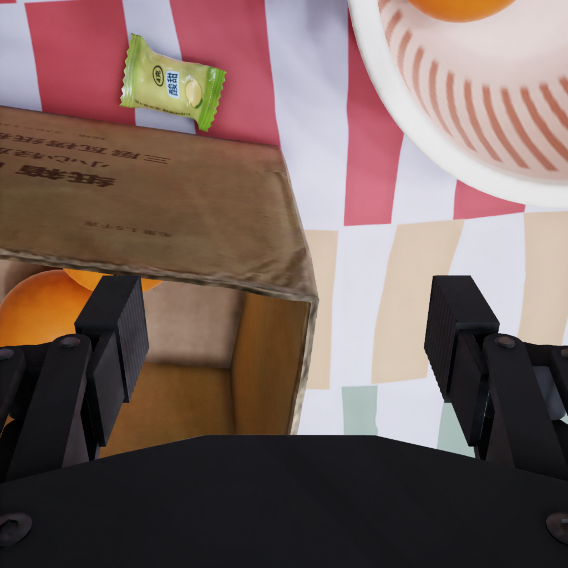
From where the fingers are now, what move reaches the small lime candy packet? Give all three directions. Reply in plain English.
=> 50 millimetres left, 18 millimetres up and 168 millimetres forward to reach the small lime candy packet.
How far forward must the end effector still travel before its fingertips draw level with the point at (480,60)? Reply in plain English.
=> 190 millimetres in the pointing direction.
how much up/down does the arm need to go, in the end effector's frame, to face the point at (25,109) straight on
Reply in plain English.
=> Nudge it 9 millimetres up.
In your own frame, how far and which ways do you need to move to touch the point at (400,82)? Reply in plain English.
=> Go 40 millimetres right, 32 millimetres up and 105 millimetres forward.
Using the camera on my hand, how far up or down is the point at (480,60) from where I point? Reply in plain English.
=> I'd say 29 millimetres up.
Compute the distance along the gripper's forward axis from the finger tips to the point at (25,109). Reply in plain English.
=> Around 175 millimetres forward.
